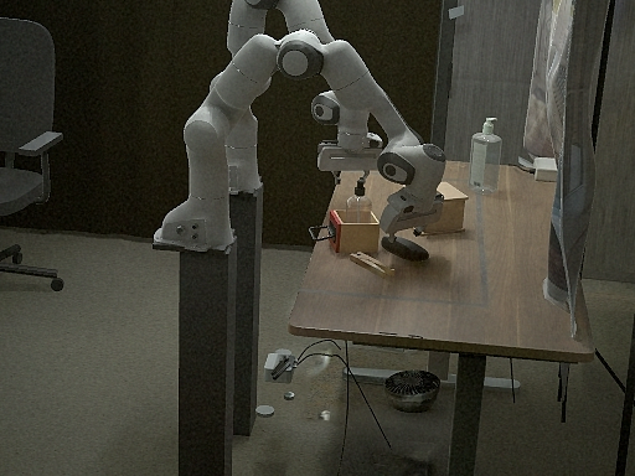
Q: I'd like the distance from the camera to point (251, 145). Use meters. Just the number.
A: 3.85
Q: camera to the floor fan at (397, 393) longer than camera to the red fronted drawer at (344, 239)? (yes/no)
A: yes
Q: Tell me which of point (386, 249) and point (123, 336) is more distant from the lens.
A: point (123, 336)
Q: I want to know how far the dispenser bottle at (354, 203) is from the camera. Use meters. Just the number.
A: 3.43
Q: For my depth test, please say which of the dark elongated rounded case at (409, 254) and the large clear pump bottle at (485, 169) is the farther object.
A: large clear pump bottle
